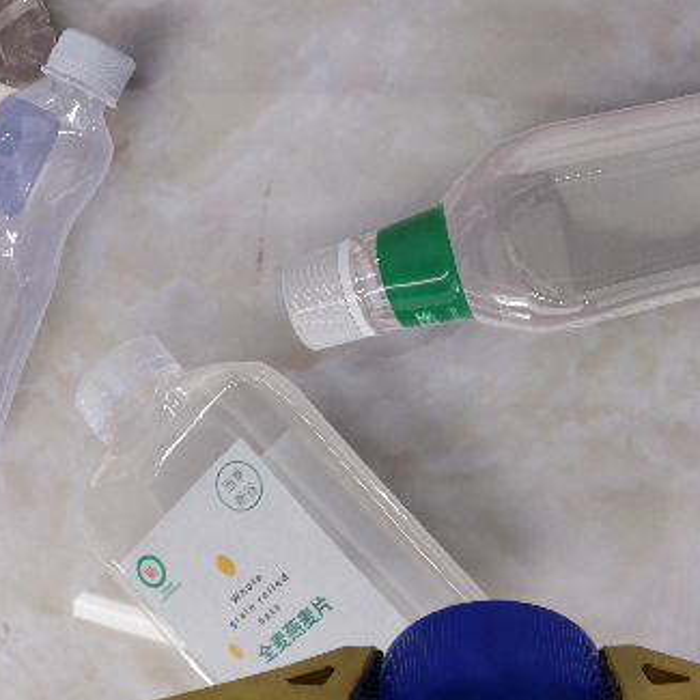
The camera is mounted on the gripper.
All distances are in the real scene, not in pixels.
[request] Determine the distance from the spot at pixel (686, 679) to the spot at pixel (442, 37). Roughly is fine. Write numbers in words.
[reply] twenty-three centimetres
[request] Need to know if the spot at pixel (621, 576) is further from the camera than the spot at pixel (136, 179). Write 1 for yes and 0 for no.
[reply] 0
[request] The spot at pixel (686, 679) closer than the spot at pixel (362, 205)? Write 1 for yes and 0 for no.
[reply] 1
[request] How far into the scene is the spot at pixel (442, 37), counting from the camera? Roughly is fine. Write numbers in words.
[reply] twenty-three centimetres
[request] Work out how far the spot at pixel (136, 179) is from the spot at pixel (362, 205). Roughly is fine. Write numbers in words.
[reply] nine centimetres
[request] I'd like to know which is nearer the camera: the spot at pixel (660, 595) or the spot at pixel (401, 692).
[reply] the spot at pixel (401, 692)
